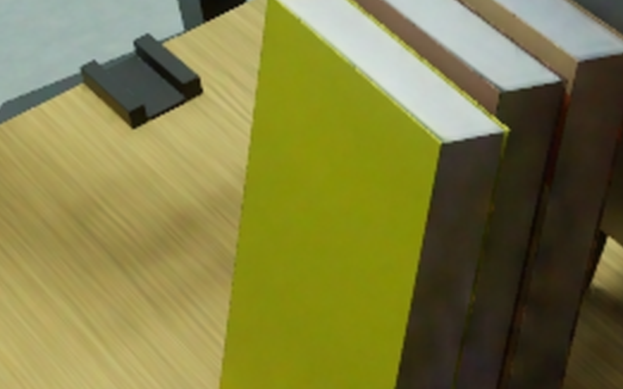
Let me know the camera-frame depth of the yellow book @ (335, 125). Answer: 84.8 centimeters
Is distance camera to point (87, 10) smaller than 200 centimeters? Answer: no
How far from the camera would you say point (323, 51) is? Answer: 84.6 centimeters
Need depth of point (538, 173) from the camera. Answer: 84.1 centimeters
